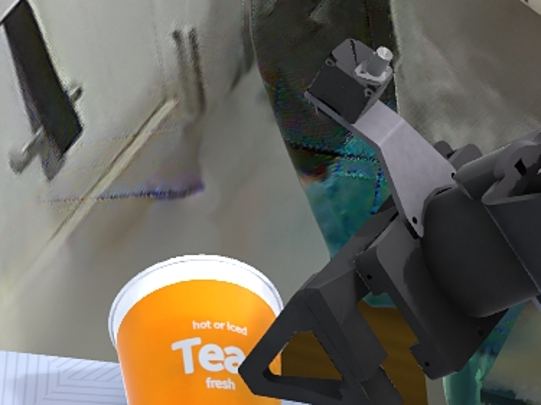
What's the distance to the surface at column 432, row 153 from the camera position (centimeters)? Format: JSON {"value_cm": 106.5}
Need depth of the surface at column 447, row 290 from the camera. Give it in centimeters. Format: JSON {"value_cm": 104.0}
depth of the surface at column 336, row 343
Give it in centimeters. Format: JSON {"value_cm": 102.4}
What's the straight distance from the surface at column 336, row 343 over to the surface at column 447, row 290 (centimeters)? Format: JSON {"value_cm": 5.5}
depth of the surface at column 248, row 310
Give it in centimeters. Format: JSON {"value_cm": 117.4}
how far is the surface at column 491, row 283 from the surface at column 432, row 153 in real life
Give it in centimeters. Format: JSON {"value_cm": 7.0}
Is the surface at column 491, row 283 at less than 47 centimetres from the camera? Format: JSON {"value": false}
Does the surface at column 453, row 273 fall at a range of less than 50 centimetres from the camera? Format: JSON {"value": false}
